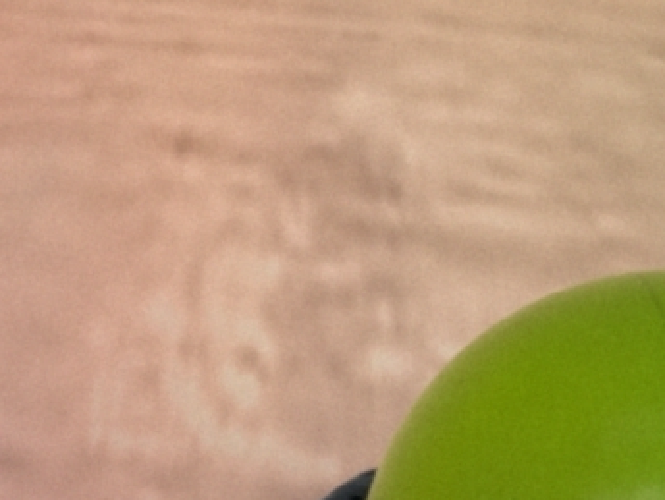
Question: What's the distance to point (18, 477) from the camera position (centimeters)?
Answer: 27.8 centimeters

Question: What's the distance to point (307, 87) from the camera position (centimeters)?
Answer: 30.8 centimeters

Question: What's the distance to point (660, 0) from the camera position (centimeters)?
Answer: 31.1 centimeters

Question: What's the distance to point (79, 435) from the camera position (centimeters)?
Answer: 28.0 centimeters

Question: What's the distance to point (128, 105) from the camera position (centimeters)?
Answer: 30.9 centimeters

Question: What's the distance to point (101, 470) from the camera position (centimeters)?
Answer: 27.7 centimeters

